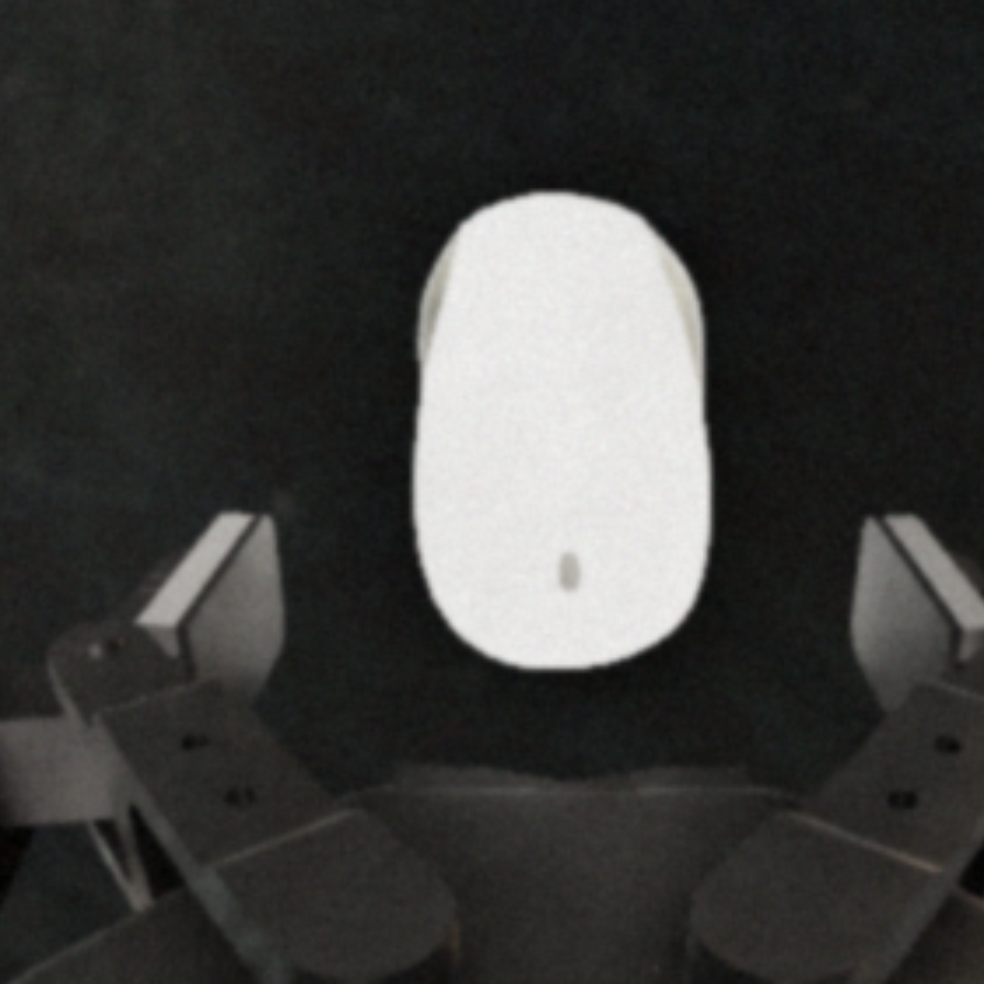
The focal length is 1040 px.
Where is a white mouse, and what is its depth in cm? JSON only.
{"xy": [593, 492], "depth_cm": 19.7}
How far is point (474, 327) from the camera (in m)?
0.199
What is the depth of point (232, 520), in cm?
14.0
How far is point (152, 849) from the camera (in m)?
0.083
